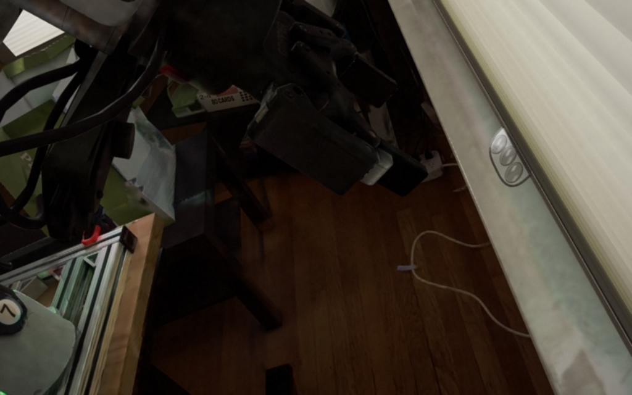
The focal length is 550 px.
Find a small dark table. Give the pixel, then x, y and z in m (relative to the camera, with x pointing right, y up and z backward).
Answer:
(216, 265), at (-0.264, -0.179, -1.446)

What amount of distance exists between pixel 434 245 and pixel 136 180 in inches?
33.98

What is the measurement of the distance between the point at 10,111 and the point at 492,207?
137.0cm

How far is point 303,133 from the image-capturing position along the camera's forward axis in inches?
9.82

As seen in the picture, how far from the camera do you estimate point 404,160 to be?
29.3cm

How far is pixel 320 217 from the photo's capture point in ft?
6.267

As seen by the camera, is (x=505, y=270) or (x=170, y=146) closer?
(x=505, y=270)

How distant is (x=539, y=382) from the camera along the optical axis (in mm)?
1239

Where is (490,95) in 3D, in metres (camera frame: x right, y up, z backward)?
(0.130, 0.076, -0.406)

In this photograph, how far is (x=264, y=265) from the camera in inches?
73.23

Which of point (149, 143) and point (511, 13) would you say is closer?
point (511, 13)

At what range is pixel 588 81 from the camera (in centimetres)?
15.7

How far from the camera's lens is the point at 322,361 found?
151.0 cm

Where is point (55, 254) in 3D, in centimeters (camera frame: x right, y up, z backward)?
(-48.1, -10.5, -100.6)

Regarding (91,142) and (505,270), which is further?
(505,270)

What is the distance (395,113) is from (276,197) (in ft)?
1.835

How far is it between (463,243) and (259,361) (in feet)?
2.247

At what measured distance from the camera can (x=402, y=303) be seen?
1.530 metres
